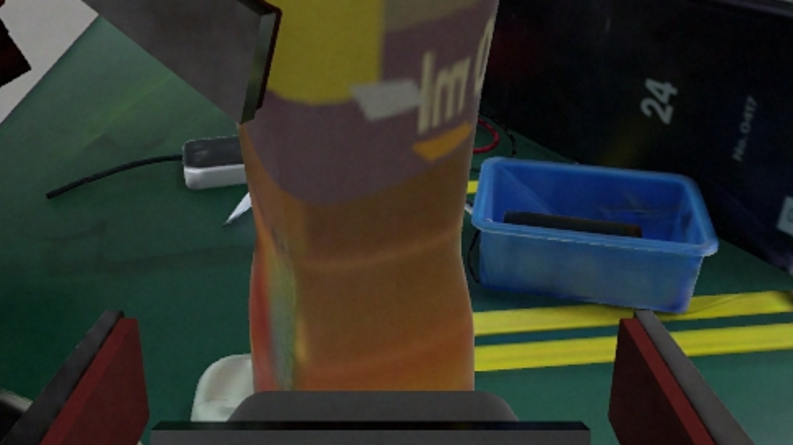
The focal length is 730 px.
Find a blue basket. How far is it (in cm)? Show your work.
Position in the image: (614, 266)
Opposite edges: (471, 217), (717, 248)
Size in pixels = √((717 − 471)² + (248 − 217)²) = 248 px
Physical size ≈ 14.7 cm
Depth = focal length × physical size ÷ size in pixels = 730 × 14.7 ÷ 248 = 43.3 cm
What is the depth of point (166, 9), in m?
0.141
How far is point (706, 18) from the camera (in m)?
0.501
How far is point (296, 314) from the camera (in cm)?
17.3
